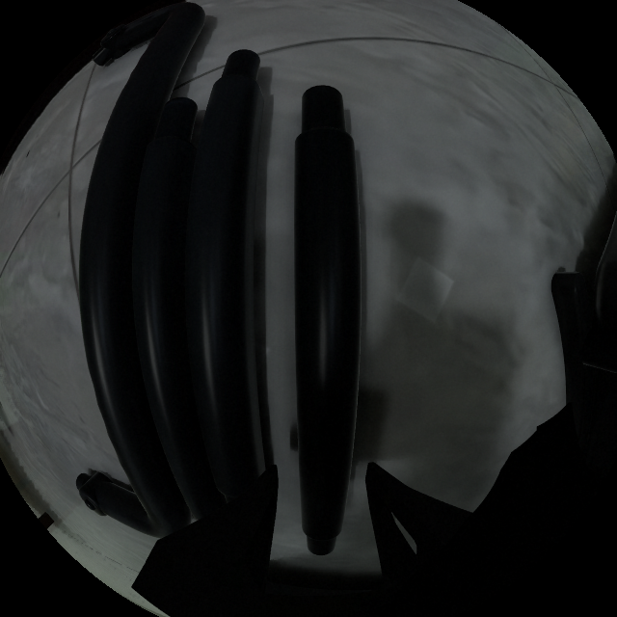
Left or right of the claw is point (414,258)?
The lateral correction needed for point (414,258) is to the right.

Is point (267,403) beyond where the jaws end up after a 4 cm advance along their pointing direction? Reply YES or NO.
NO

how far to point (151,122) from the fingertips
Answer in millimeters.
Straight-line range from the fingertips to point (151,122): 216 mm.

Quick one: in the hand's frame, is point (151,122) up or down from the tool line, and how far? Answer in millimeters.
The gripper's vertical error to point (151,122), expressed in its own frame, is 192 mm up.

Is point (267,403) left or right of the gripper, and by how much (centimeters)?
In the left-right direction, point (267,403) is displaced from the claw by 2.9 cm to the left.

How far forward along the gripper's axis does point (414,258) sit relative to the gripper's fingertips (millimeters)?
Point (414,258) lies ahead of the gripper tips, along the gripper axis, by 23 mm.

